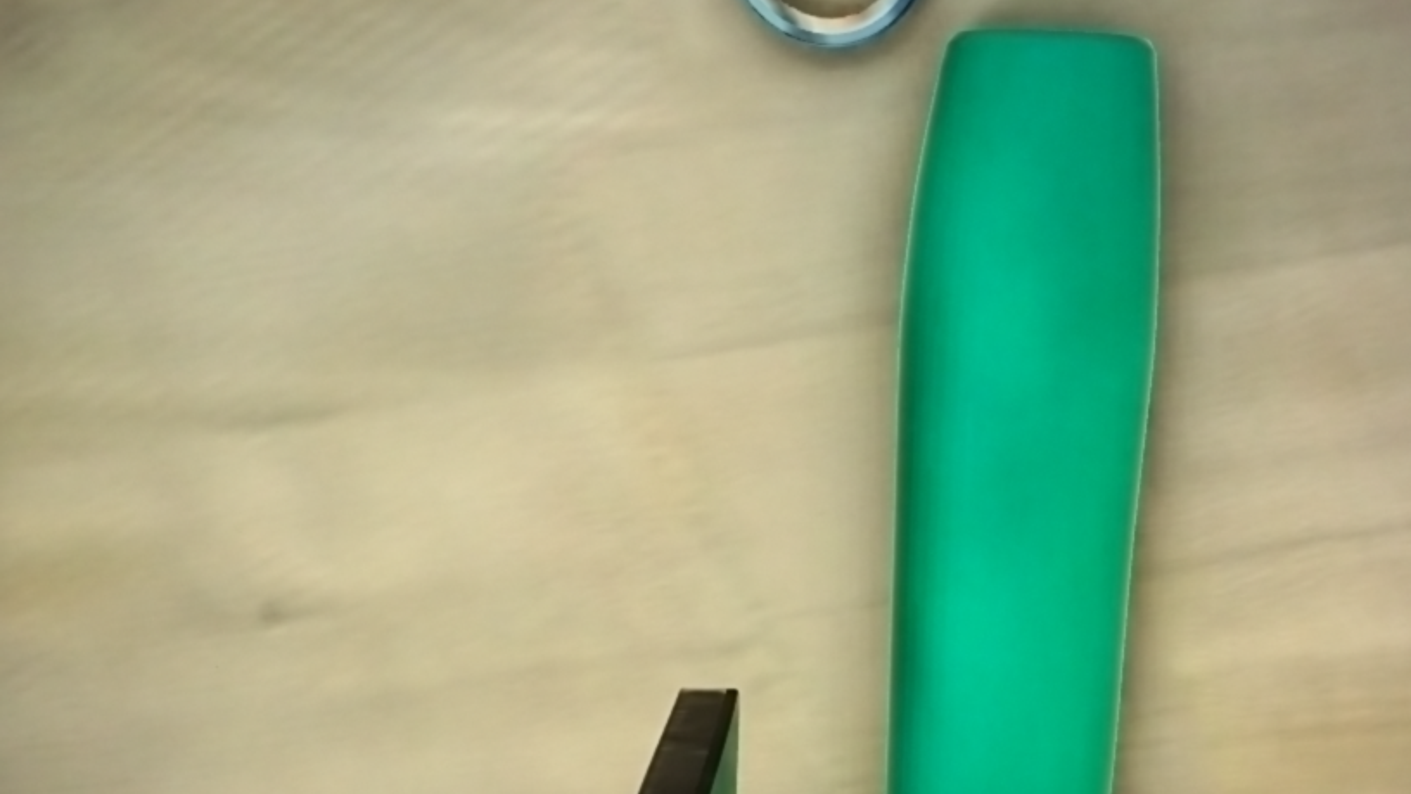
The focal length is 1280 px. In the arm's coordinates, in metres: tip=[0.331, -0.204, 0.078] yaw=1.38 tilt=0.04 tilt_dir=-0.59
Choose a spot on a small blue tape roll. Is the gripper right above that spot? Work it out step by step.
Small blue tape roll: at (874, 21)
Where the gripper would land: (1025, 529)
Offset right in the picture ≈ -0.030 m
Offset up in the picture ≈ 0.086 m
Picture right, in the arm's axes = (cos(yaw), sin(yaw)) = (cos(1.38), sin(1.38)) = (0.190, 0.982)
Picture up, in the arm's axes = (-sin(yaw), cos(yaw)) = (-0.982, 0.190)
Move = offset right * picture right + offset up * picture up = -0.030 * (0.190, 0.982) + 0.086 * (-0.982, 0.190) = (-0.090, -0.013) m
Goal = tip + move = (0.331, -0.204) + (-0.090, -0.013) = (0.241, -0.217) m
Distance to move = sqrt((-0.090)^2 + (-0.013)^2) = 0.091 m
Lined up (within 0.02 m)? 0.091 >= 0.02, so no
